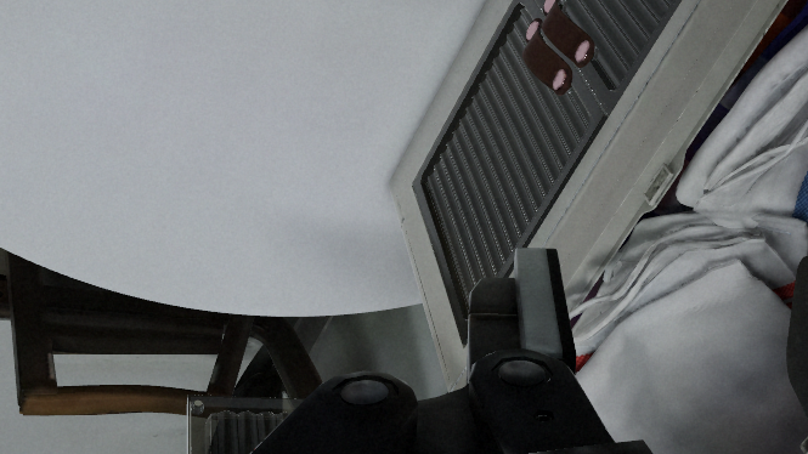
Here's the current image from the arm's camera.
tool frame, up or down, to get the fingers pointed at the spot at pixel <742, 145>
down
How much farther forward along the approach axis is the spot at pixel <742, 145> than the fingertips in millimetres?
around 401 mm
